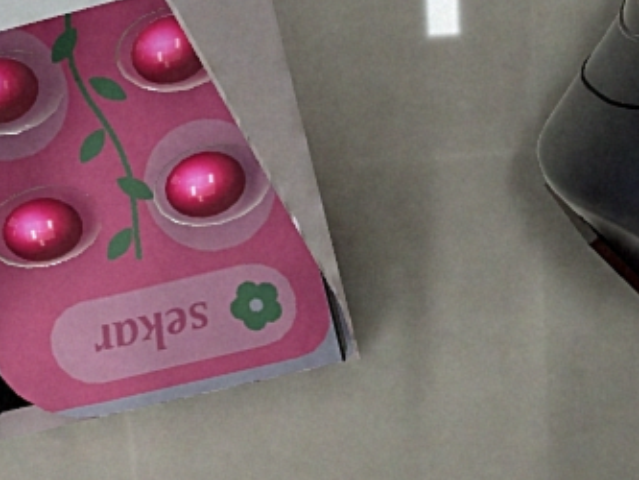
Please compare point (25, 164) and point (632, 31) and say which is nearer to the camera. point (632, 31)
In this picture, how far from the camera is point (248, 287)? Measure in meters. 0.219 m
Need depth of point (165, 273) from the camera. Measure in meters. 0.219 m
Estimate the distance that separates point (73, 338) and point (165, 273). Measure in meters. 0.024 m
